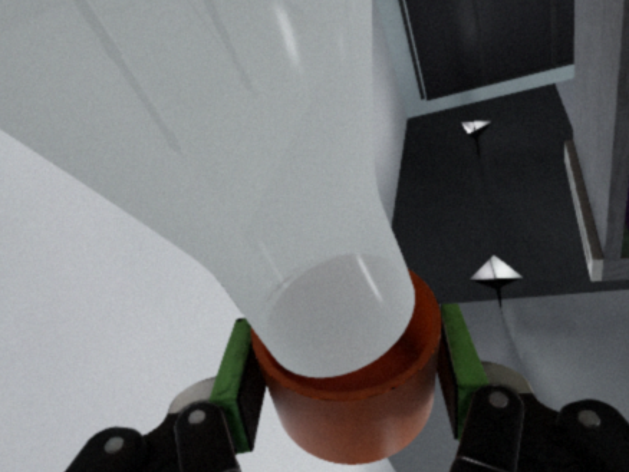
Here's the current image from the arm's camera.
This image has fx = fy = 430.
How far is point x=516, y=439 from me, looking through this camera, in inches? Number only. 3.5
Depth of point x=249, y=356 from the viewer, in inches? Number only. 5.0
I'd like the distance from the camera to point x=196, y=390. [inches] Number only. 4.8
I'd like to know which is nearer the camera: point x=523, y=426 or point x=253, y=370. point x=523, y=426
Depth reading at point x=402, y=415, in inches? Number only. 4.6
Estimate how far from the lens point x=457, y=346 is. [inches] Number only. 4.7
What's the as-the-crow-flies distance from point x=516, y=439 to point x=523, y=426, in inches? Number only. 0.4
